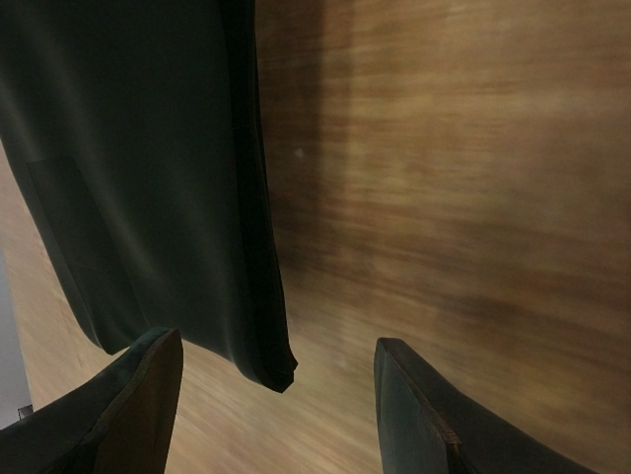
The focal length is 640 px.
L/R of the surface at [327, 412] w.r.t. gripper: Right.
sensor-to-surface at [35, 15] distance: 0.191 m.
TCP lateral offset to the surface at [311, 169]: 0.007 m right.
lens-to-surface at [311, 169] distance: 0.183 m.
required lateral move for the surface at [35, 15]: Left.
the surface at [327, 412] along-axis offset from fingertips: 0.014 m.
